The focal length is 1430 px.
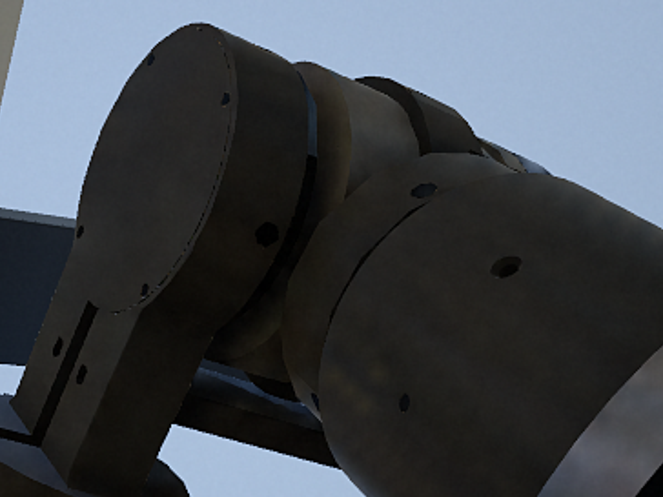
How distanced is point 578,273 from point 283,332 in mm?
98

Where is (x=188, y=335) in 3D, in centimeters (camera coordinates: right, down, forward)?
(-3.7, 2.3, 37.4)

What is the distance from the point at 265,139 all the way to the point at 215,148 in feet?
0.041

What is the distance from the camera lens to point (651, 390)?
20.6cm

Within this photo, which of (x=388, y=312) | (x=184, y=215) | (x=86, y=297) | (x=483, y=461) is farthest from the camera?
(x=86, y=297)

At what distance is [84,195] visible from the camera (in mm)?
416

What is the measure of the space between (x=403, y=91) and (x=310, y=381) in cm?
9.4

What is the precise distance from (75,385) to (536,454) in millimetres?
159

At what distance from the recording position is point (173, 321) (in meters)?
0.370

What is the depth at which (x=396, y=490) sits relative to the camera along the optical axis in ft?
1.015

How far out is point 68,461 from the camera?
374 millimetres

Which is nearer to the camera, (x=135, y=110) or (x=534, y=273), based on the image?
(x=534, y=273)

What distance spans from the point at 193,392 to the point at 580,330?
15.0 cm

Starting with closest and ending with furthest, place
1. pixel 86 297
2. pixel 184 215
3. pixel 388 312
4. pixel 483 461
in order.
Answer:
pixel 483 461
pixel 388 312
pixel 184 215
pixel 86 297

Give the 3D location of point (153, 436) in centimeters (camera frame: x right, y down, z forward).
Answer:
(-4.7, 5.0, 37.9)

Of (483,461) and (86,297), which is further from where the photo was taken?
(86,297)

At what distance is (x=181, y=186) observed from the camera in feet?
1.203

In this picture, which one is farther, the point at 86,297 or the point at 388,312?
the point at 86,297

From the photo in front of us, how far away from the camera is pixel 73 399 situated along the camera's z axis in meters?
0.382

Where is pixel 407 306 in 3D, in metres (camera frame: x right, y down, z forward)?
(0.016, 0.013, 0.313)

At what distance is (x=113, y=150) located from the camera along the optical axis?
0.408m

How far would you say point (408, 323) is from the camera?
1.017 feet

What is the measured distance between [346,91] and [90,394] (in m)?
0.106
